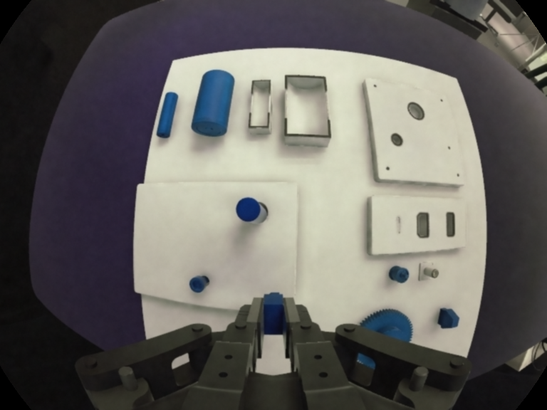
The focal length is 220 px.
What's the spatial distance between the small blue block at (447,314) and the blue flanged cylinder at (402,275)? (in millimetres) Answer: 79 mm
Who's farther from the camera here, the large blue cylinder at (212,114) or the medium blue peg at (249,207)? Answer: The large blue cylinder
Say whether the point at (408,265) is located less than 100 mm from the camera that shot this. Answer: No
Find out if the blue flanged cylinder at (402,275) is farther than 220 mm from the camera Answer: No
